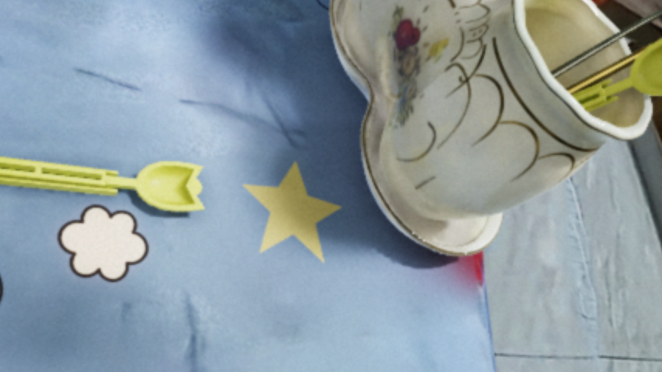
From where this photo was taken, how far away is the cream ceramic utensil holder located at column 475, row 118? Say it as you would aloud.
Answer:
Twenty-two centimetres.
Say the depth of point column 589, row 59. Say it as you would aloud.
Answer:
Twenty-five centimetres.
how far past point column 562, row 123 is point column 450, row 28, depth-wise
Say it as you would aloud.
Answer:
Four centimetres.
